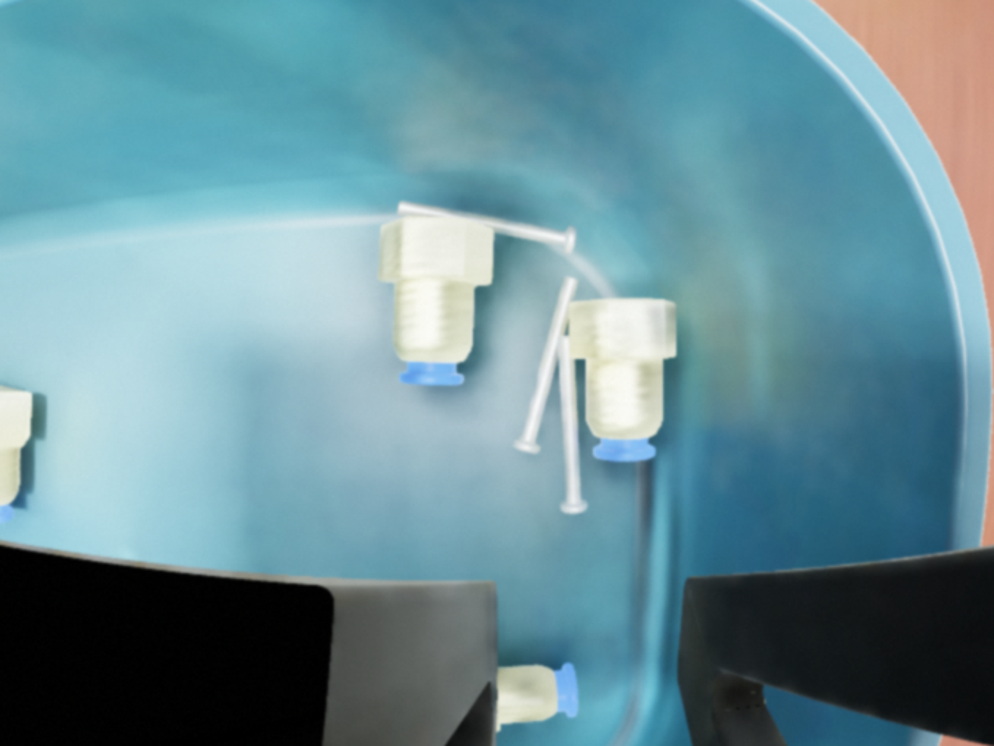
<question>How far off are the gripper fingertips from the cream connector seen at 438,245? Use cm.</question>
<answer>5.9 cm</answer>
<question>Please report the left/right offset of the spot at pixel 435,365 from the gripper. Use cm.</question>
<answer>2.2 cm left</answer>
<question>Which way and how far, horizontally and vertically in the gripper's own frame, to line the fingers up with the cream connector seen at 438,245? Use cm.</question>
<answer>2.1 cm left; 5.0 cm up</answer>
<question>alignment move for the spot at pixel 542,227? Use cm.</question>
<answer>0.5 cm left; 5.5 cm up</answer>
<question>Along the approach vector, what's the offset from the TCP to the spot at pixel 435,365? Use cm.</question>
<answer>2.8 cm</answer>
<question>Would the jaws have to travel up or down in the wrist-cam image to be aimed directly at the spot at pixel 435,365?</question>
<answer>up</answer>
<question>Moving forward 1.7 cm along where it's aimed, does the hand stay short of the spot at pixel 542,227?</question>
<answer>yes</answer>
